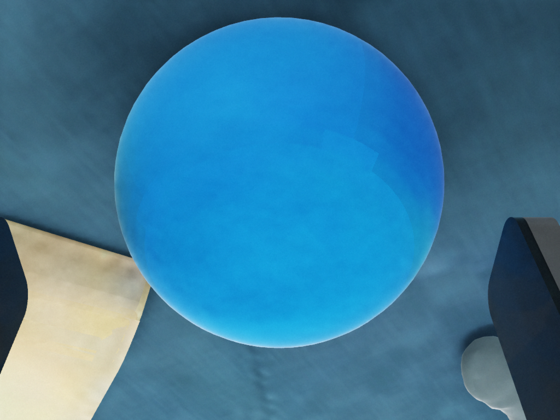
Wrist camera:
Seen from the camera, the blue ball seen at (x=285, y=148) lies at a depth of 0.10 meters.
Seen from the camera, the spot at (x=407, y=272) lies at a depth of 0.12 meters.
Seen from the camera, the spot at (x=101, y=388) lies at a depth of 0.18 meters.
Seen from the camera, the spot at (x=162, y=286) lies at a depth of 0.12 meters.
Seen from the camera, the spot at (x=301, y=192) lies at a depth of 0.10 meters.
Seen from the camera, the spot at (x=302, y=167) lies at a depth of 0.10 meters.
